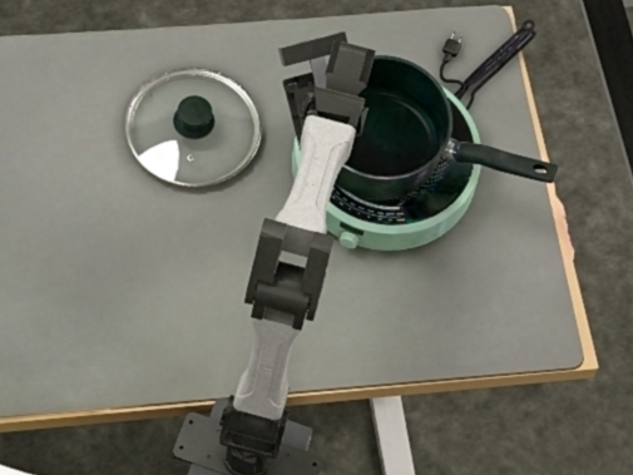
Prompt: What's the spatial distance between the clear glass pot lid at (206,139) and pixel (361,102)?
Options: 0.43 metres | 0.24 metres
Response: 0.43 metres

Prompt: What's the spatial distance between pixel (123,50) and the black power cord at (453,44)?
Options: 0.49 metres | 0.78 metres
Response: 0.49 metres

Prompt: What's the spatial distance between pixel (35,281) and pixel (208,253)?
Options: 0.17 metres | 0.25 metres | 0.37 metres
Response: 0.25 metres

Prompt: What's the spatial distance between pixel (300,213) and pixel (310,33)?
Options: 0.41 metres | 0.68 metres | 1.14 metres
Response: 0.68 metres

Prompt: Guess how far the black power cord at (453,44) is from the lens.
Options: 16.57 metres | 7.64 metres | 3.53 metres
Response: 3.53 metres

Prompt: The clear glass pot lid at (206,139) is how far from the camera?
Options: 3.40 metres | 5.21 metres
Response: 3.40 metres

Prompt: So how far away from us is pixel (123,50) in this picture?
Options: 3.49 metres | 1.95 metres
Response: 3.49 metres

